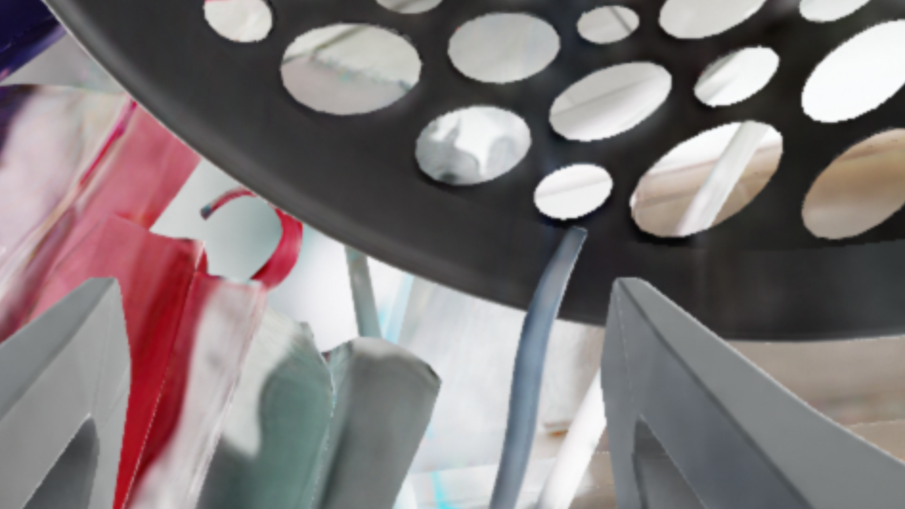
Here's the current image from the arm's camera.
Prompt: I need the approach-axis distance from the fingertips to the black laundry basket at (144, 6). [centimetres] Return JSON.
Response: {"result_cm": 24.1}

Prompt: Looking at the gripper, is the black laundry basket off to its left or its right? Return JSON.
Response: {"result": "left"}

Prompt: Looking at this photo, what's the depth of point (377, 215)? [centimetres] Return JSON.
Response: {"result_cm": 40.0}

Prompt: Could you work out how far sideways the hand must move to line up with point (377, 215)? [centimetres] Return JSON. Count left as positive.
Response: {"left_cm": -0.4}

